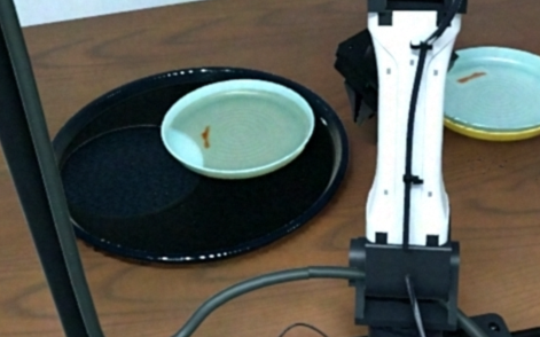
Looking through the camera, the yellow plate at <516, 134> is about 114 cm away.
The z-distance from the camera to the surface at <514, 171> is 111 cm.
The range from the camera to the surface at <21, 20> is 143 cm.
From the viewpoint of this photo, the light blue plate at <188, 158> is 116 cm away.
The straight-line distance between the yellow plate at <516, 134> and the light blue plate at <188, 158> is 38 cm.
In camera coordinates, the surface at <30, 101> has a depth of 56 cm.
